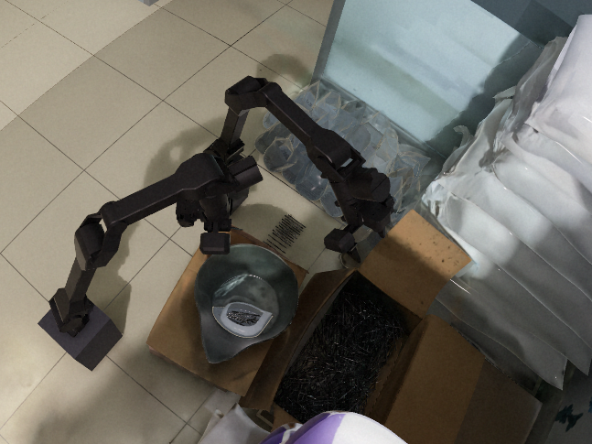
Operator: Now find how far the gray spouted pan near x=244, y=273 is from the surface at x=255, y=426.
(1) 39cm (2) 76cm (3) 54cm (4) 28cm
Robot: 1
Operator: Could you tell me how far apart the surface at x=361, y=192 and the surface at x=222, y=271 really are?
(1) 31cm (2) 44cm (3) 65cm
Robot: 2
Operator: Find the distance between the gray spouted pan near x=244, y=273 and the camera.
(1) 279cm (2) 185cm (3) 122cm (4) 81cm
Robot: 3
